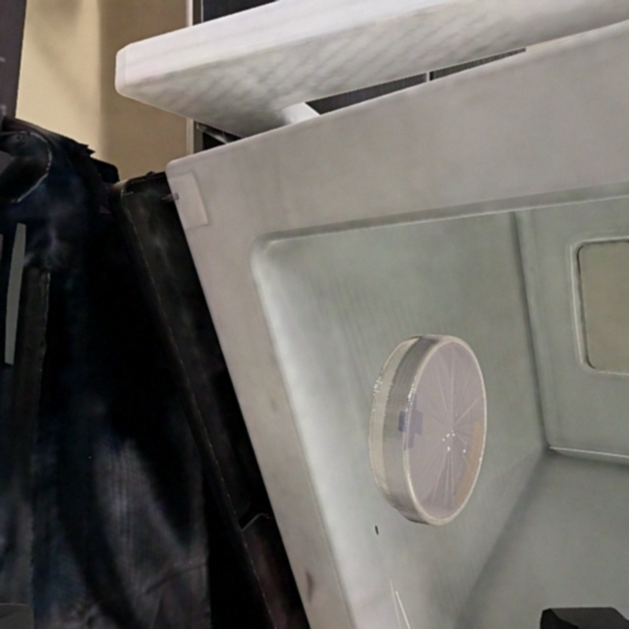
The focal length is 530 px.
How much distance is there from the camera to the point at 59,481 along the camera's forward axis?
219 mm

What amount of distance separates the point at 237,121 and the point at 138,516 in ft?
0.637

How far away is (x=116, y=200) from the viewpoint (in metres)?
0.198

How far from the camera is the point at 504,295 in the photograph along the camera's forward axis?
1.263 ft

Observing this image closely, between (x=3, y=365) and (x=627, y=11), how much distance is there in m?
0.249

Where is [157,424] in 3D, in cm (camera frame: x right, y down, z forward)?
(-7.5, 5.2, 25.4)

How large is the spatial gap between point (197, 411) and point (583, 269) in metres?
0.297

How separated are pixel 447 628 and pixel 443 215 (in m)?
0.274

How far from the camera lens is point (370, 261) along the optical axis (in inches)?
9.76

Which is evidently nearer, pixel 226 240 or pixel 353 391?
pixel 226 240

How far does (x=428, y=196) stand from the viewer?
0.142 meters

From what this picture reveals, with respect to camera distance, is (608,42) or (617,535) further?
(617,535)

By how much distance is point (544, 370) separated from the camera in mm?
428

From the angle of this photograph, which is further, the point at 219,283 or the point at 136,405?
the point at 136,405

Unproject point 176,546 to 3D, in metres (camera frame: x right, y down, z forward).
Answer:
(-0.067, 0.113, 0.261)

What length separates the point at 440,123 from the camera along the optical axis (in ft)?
0.436

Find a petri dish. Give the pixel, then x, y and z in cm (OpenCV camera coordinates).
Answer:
[376,409], at (2.9, 4.4, 24.6)

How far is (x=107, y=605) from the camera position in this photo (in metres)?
0.232
